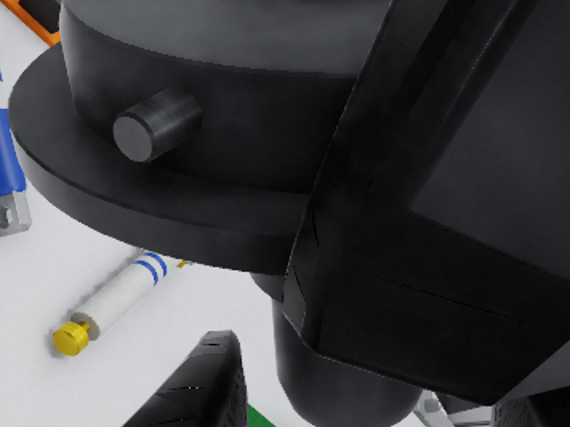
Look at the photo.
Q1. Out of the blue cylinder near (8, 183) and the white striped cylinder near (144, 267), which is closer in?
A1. the blue cylinder

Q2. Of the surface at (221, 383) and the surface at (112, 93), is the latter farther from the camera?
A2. no

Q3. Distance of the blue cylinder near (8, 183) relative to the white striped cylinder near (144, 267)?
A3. 7.3 cm

